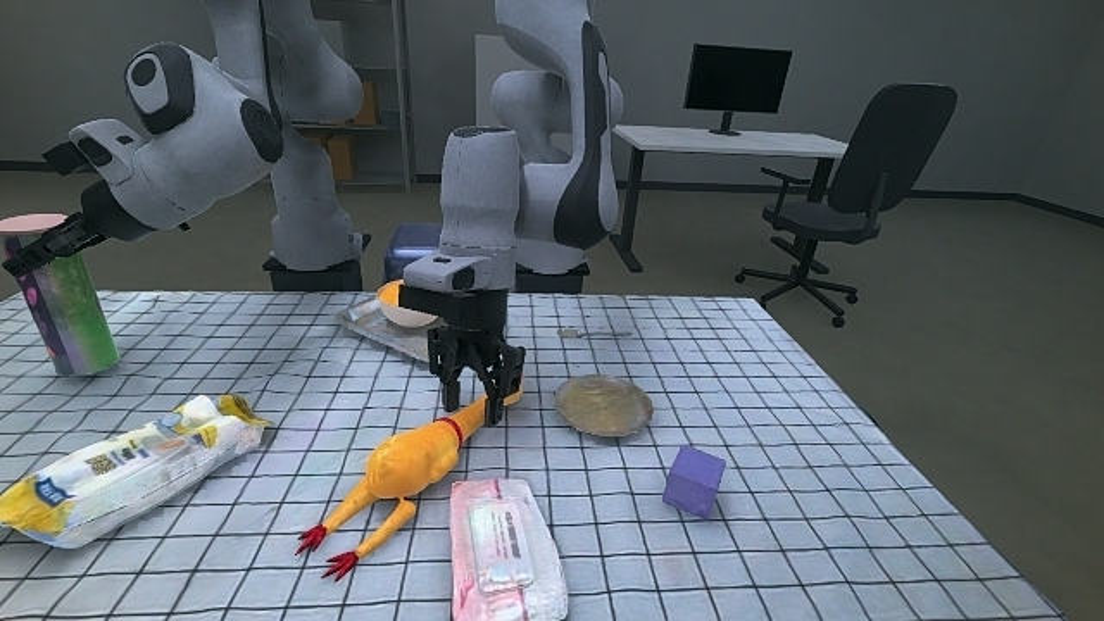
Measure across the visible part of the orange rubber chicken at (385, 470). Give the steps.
Actual size ≈ 6.0 cm
Edge pixels: (369, 456), (413, 494)
Apparent size = √((413 - 369)² + (494 - 456)²) = 58 px
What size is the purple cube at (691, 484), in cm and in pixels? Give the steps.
Actual size ≈ 6.6 cm
Edge pixels: (683, 510), (703, 452)
Apparent size = √((703 - 683)² + (510 - 452)²) = 61 px
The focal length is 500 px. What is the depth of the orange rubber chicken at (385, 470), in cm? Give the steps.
Depth = focal length × actual size / apparent size = 500 × 6.0 / 58 = 51.7 cm
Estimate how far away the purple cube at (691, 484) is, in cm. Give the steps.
Depth = focal length × actual size / apparent size = 500 × 6.6 / 61 = 54.1 cm
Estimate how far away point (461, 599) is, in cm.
42.6
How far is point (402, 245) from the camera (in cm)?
110.5
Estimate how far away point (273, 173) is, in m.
0.95
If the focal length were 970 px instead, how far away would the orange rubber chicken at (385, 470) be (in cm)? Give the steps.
Depth = focal length × actual size / apparent size = 970 × 6.0 / 58 = 100.3 cm
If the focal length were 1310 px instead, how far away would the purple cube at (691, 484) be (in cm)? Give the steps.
Depth = focal length × actual size / apparent size = 1310 × 6.6 / 61 = 141.7 cm
